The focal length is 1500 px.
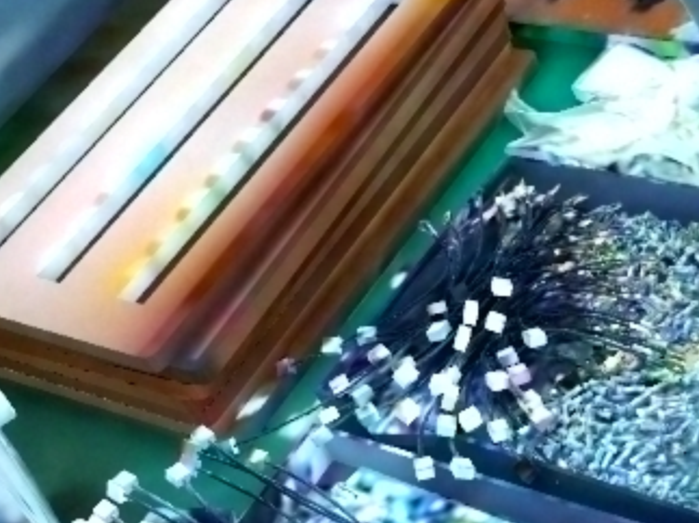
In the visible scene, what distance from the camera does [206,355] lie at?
67.9cm

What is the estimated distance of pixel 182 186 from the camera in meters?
0.77

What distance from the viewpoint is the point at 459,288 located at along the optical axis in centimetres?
68.2

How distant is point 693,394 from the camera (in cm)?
63.5

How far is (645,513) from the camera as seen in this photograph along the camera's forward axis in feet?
1.91

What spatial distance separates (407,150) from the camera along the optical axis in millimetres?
792

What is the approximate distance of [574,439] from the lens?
0.63 metres

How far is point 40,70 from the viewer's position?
1.06 m

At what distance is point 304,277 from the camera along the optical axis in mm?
742
